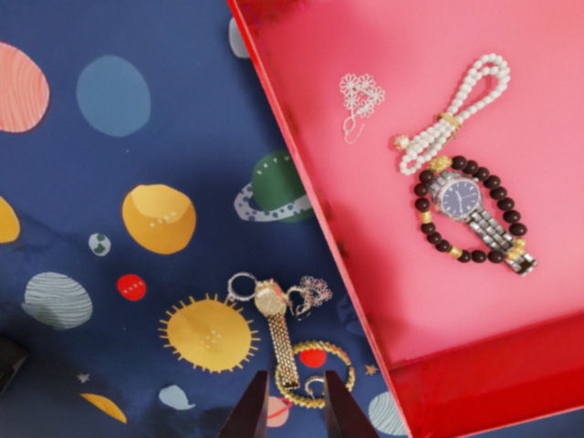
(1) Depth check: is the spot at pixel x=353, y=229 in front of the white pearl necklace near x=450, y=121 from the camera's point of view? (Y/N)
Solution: N.
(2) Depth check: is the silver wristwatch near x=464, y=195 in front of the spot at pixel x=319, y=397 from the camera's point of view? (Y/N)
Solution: Y.
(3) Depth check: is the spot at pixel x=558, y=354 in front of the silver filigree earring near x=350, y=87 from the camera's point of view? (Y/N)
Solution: N.
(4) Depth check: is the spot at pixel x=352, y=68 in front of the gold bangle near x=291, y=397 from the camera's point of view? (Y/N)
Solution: Y.
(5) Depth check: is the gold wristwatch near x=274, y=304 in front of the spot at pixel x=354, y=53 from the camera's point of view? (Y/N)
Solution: N.
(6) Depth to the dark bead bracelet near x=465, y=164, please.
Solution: 13.6 centimetres.
